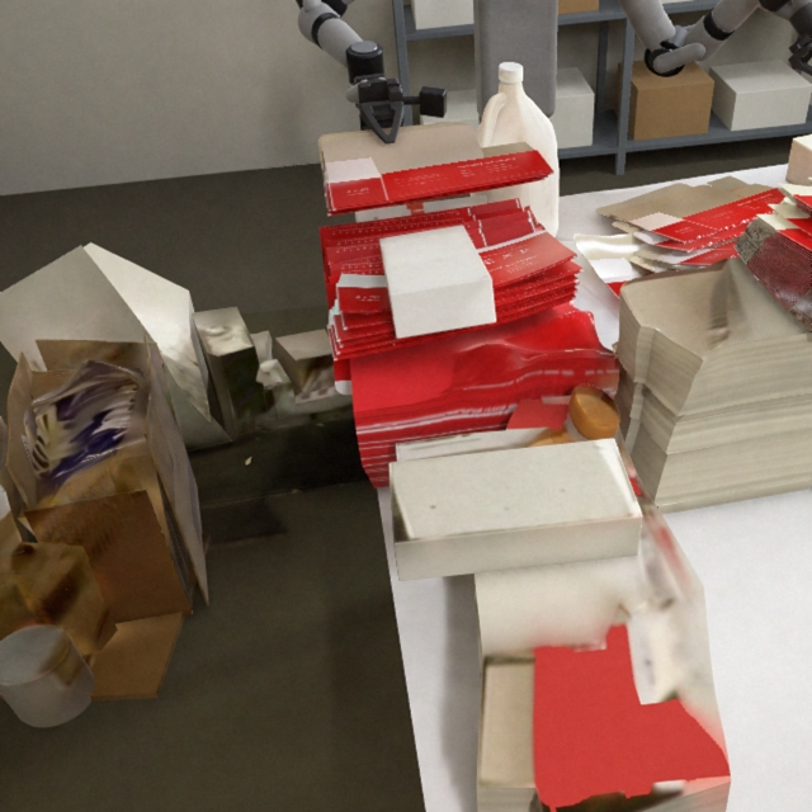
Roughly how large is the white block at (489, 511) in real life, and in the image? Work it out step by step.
True span ≈ 22.9 cm
Opposite edges: (392, 522), (635, 495)
Apparent span = √((635 − 392)² + (522 − 495)²) = 244 px
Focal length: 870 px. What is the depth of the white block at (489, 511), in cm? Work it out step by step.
Distance = focal length × true span ÷ apparent span = 870 × 22.9 ÷ 244 = 81.7 cm
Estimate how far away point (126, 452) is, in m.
1.827
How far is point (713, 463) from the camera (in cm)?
98.4
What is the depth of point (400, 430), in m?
1.028
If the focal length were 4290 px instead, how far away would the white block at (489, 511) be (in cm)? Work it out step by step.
Distance = focal length × true span ÷ apparent span = 4290 × 22.9 ÷ 244 = 402.6 cm
